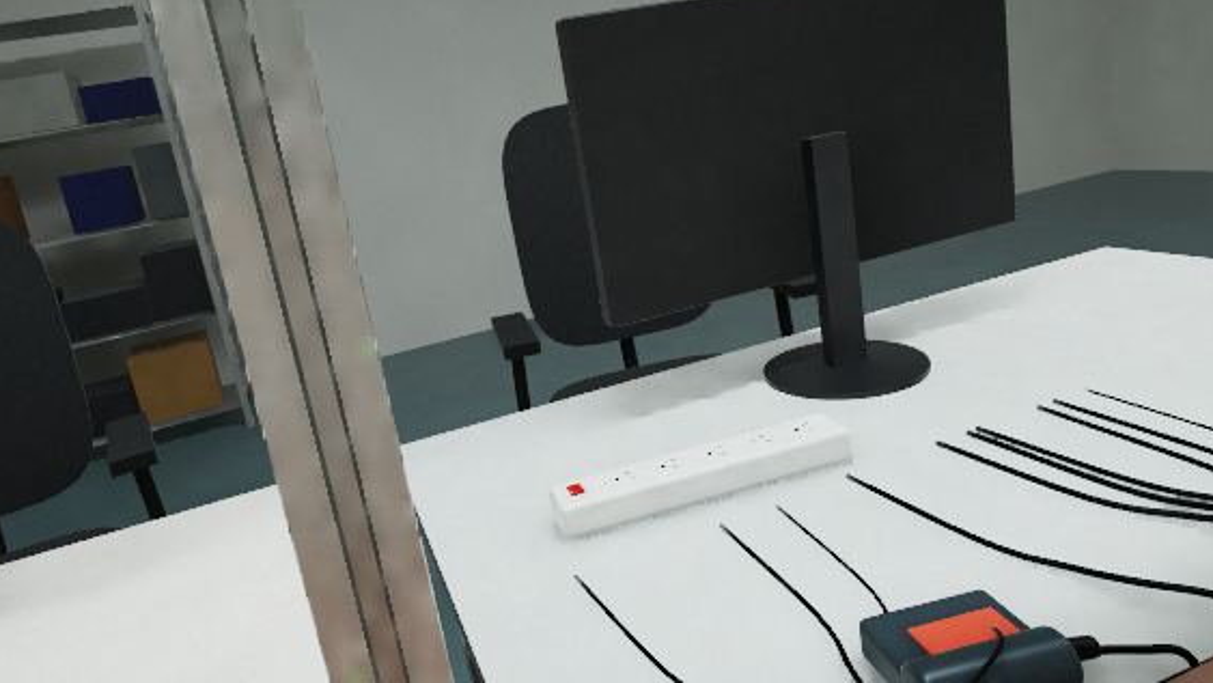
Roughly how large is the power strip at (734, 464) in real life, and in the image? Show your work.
Real span ≈ 30.4 cm
Endpoints: (554, 514), (850, 433)
Span in pixels = √((850 − 554)² + (514 − 433)²) = 307 px
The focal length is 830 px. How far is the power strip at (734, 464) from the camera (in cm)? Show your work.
Distance = focal length × real span ÷ span in pixels = 830 × 30.4 ÷ 307 = 82.2 cm
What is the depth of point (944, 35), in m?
1.033
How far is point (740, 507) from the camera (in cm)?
77.5
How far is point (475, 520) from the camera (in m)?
0.844
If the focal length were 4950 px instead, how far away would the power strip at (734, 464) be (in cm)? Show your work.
Distance = focal length × real span ÷ span in pixels = 4950 × 30.4 ÷ 307 = 490.2 cm
